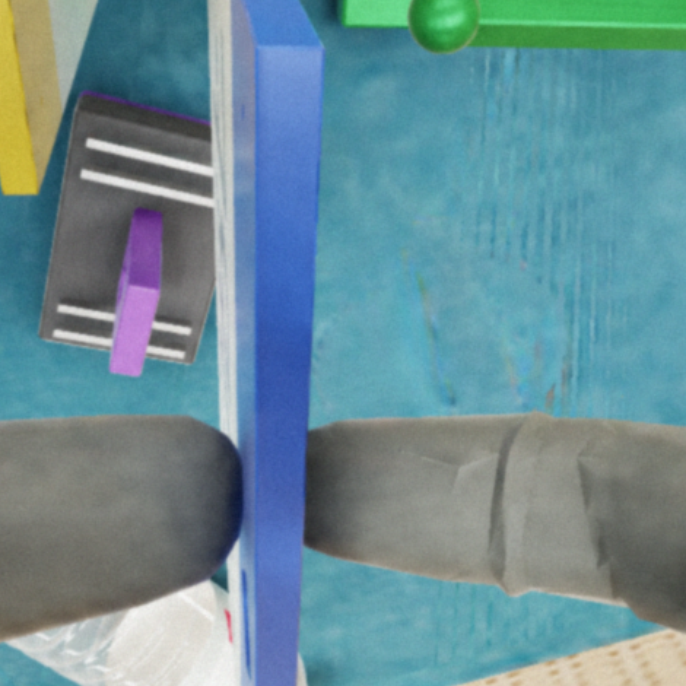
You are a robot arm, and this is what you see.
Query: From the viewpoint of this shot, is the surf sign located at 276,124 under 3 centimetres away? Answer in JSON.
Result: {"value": false}
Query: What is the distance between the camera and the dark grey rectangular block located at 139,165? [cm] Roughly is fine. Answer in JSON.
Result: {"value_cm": 26}
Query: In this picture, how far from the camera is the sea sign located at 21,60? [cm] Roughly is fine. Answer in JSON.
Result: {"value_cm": 9}
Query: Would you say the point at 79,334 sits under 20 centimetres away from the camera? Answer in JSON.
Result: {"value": false}
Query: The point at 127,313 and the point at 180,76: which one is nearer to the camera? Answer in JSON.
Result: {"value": "point at 127,313"}
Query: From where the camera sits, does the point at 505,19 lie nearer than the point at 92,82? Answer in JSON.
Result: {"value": true}
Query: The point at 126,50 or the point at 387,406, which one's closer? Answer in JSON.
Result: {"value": "point at 126,50"}
